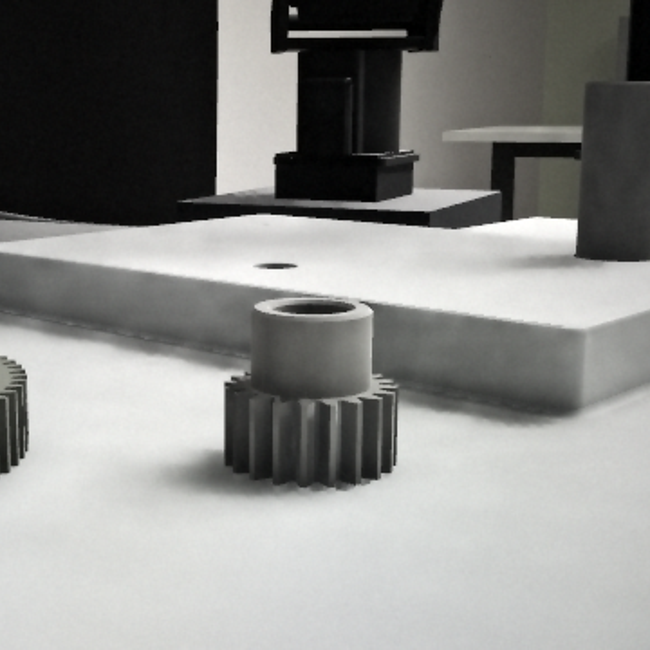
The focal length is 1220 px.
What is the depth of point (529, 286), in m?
0.217
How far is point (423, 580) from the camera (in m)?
0.121
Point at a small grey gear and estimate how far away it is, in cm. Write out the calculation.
Pixel: (318, 428)
Edges: (223, 392), (399, 392)
Apparent size = 399 - 223 = 176 px
Physical size: about 2.2 cm
Distance from the camera = focal length * physical size / apparent size = 1220 * 2.2 / 176 = 15.2 cm
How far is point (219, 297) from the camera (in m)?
0.227
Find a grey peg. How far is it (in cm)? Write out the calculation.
Pixel: (632, 174)
Edges: (616, 261), (626, 81)
Apparent size = sqrt((626 - 616)^2 + (261 - 81)^2) = 180 px
Physical size: about 3.6 cm
Distance from the camera = focal length * physical size / apparent size = 1220 * 3.6 / 180 = 24.4 cm
